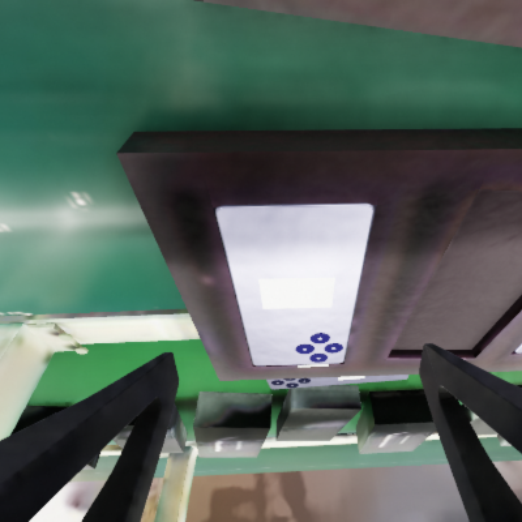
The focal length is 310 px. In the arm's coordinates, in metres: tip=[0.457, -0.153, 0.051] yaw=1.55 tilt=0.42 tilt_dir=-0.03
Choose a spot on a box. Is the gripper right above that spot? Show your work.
Box: at (308, 413)
Going straight down, the gripper lands at: (296, 235)
Error right in the image: about 0.010 m
Error up in the image: about -0.292 m
Image right, in the arm's axes = (cos(yaw), sin(yaw)) = (cos(1.55), sin(1.55)) = (0.021, 1.000)
Image up, in the arm's axes = (-sin(yaw), cos(yaw)) = (-1.000, 0.021)
Move = error right * image right + error up * image up = 0.010 * (0.021, 1.000) + (-0.292) * (-1.000, 0.021) = (0.292, 0.004) m
Goal = tip + move = (0.457, -0.153) + (0.292, 0.004) = (0.749, -0.149) m
Distance to move = sqrt(0.292^2 + 0.004^2) = 0.292 m
Lined up (within 0.02 m)? 0.292 >= 0.02, so no
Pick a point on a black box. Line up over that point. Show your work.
Black box: at (411, 420)
Going straight down, the gripper lands at: (296, 235)
Error right in the image: about 0.137 m
Error up in the image: about -0.308 m
Image right, in the arm's axes = (cos(yaw), sin(yaw)) = (cos(1.55), sin(1.55)) = (0.021, 1.000)
Image up, in the arm's axes = (-sin(yaw), cos(yaw)) = (-1.000, 0.021)
Move = error right * image right + error up * image up = 0.137 * (0.021, 1.000) + (-0.308) * (-1.000, 0.021) = (0.311, 0.131) m
Goal = tip + move = (0.457, -0.153) + (0.311, 0.131) = (0.768, -0.022) m
Distance to move = sqrt(0.311^2 + 0.131^2) = 0.337 m
Lined up to begin with (within 0.02 m)? 0.337 >= 0.02, so no
